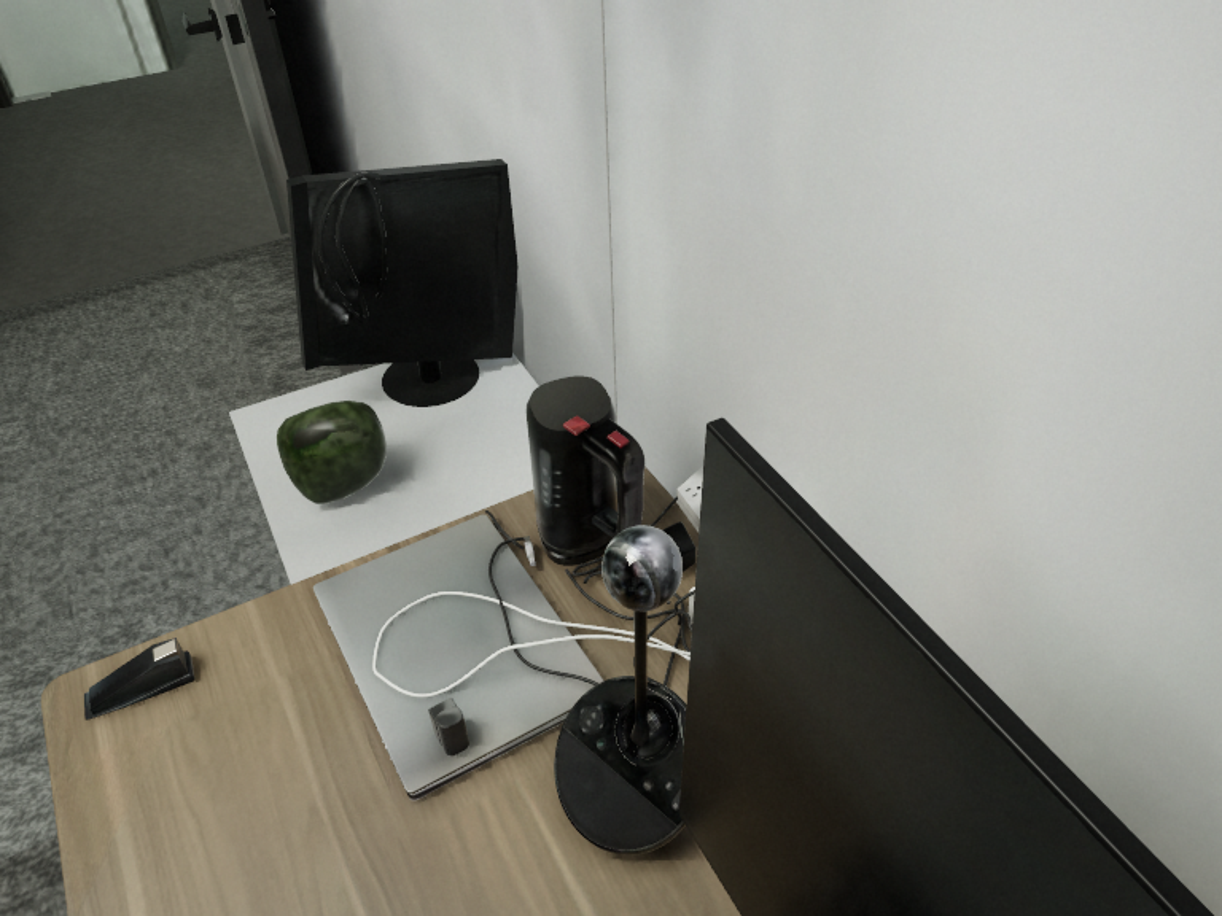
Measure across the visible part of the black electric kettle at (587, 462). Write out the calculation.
Actual size ≈ 22.1 cm
Edge pixels: (579, 375), (597, 558)
Apparent size = √((597 - 579)² + (558 - 375)²) = 184 px
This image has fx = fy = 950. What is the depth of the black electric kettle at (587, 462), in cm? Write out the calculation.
Distance = focal length × actual size / apparent size = 950 × 22.1 / 184 = 114.1 cm
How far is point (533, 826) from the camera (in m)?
0.892
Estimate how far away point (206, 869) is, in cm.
86.9
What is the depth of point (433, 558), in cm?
112.4
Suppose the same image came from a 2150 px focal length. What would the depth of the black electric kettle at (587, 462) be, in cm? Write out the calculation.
Distance = focal length × actual size / apparent size = 2150 × 22.1 / 184 = 258.2 cm
